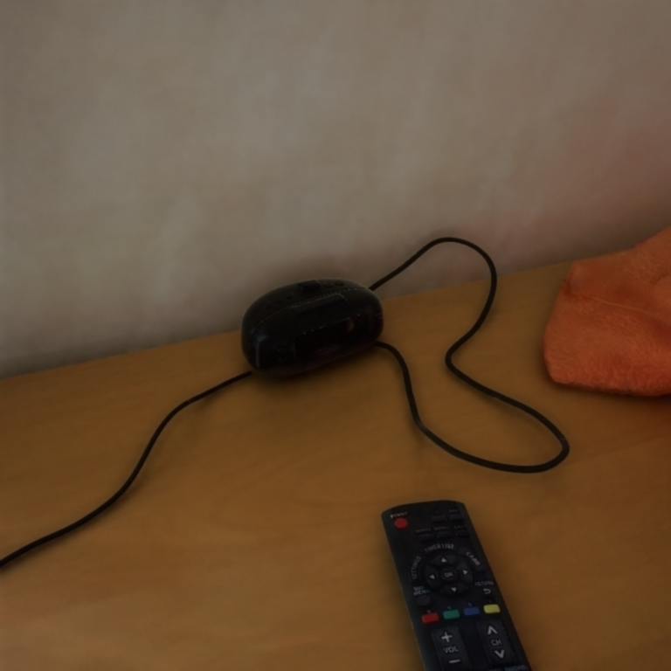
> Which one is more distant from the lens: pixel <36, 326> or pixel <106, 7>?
I'd go with pixel <36, 326>.
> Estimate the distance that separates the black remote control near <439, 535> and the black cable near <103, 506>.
They're about 0.201 metres apart.
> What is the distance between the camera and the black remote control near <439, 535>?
I'd estimate 0.432 metres.
